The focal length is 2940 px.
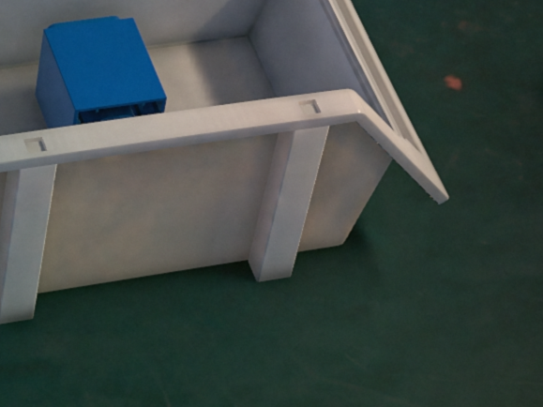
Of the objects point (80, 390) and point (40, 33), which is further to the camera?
point (40, 33)

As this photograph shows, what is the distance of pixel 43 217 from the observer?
0.905m

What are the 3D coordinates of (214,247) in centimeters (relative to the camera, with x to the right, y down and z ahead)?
(-1.9, 1.4, 96.1)

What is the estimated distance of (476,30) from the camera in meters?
1.065

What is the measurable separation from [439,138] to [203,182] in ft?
0.404

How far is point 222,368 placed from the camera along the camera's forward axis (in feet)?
3.084

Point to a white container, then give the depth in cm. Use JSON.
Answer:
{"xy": [130, 192], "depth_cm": 92.5}

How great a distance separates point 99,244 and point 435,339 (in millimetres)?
115

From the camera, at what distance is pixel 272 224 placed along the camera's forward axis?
94.6 cm

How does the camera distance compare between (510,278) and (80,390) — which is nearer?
(80,390)

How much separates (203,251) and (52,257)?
0.175ft

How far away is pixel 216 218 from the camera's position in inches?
37.36

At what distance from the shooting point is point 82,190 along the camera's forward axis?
3.006 ft

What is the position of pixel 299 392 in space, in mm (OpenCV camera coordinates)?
(9, 60, 938)

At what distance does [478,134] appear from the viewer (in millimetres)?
1029

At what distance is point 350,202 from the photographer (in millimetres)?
966

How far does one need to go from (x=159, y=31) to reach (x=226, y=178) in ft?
0.350
